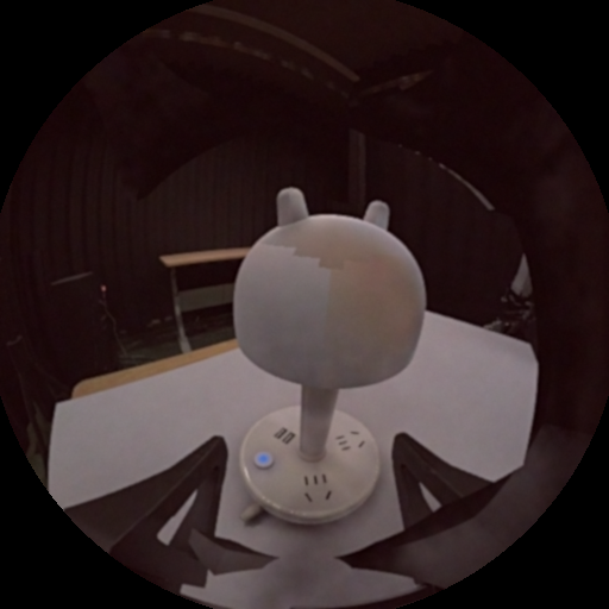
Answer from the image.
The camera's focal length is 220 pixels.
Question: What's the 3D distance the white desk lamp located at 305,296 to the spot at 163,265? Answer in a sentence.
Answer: A straight line from the white desk lamp located at 305,296 to the spot at 163,265 would be 1.94 m long.

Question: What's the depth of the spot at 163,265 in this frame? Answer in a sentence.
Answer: Looking through the camera, the spot at 163,265 is about 1.56 m away.

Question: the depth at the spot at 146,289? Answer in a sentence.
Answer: Relative to the camera, the spot at 146,289 sits at a depth of 1.51 m.

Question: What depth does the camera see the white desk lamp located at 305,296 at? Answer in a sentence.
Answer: From the lens, the white desk lamp located at 305,296 is about 0.06 m away.

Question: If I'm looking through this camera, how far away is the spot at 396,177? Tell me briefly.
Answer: The spot at 396,177 is at a depth of 1.38 m.

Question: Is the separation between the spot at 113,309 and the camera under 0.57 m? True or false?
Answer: false

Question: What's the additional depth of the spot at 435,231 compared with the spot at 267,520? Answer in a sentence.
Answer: Relative to the spot at 267,520, the spot at 435,231 is further back by 1.14 m.

